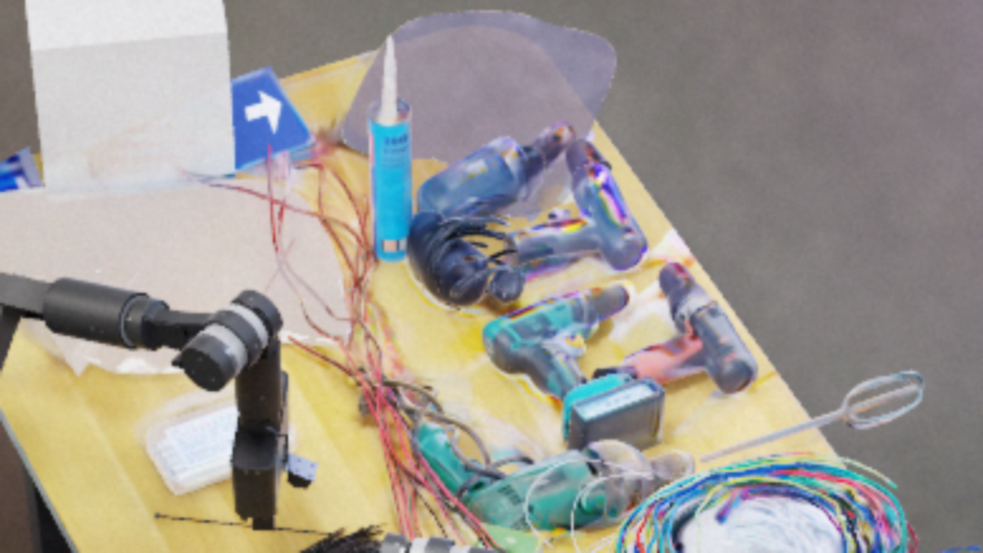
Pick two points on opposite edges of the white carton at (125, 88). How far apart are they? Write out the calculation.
True span ≈ 21.7 cm
Edges: (35, 96), (229, 80)
Span in pixels = √((229 − 35)² + (96 − 80)²) = 195 px
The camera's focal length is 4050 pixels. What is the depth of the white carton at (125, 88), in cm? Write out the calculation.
Distance from the camera = focal length × true span / span in pixels = 4050 × 21.7 / 195 = 450.7 cm
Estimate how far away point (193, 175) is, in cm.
464.7
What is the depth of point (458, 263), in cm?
449.3
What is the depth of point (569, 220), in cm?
457.1
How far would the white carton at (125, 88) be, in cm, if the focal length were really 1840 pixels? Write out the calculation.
Distance from the camera = focal length × true span / span in pixels = 1840 × 21.7 / 195 = 204.8 cm
